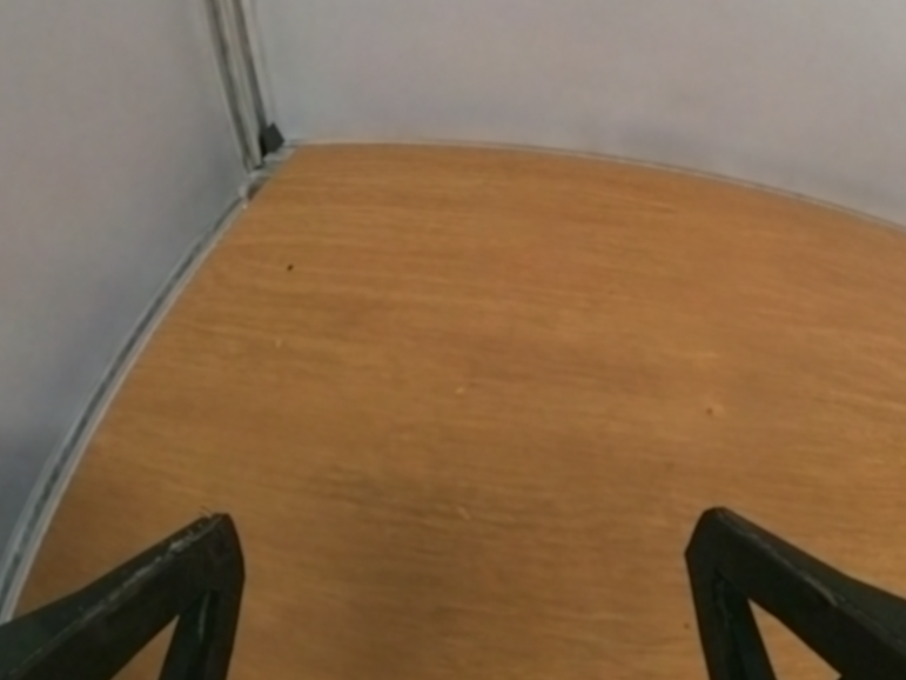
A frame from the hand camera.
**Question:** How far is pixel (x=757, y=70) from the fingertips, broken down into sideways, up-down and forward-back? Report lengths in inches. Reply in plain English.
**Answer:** 9.3 inches to the right, 5.5 inches up and 13.3 inches forward to reach pixel (x=757, y=70).

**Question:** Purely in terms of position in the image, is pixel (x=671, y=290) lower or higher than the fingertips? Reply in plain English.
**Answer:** Pixel (x=671, y=290) is higher in the image.

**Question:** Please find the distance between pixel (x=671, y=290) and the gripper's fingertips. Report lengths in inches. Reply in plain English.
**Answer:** Around 9.6 inches to pixel (x=671, y=290).

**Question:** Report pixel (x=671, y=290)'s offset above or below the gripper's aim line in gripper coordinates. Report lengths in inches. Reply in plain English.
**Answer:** The up/down offset of pixel (x=671, y=290) from the tool axis, in gripper coordinates, is 0.6 inches down.

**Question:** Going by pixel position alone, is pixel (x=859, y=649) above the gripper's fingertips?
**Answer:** No.

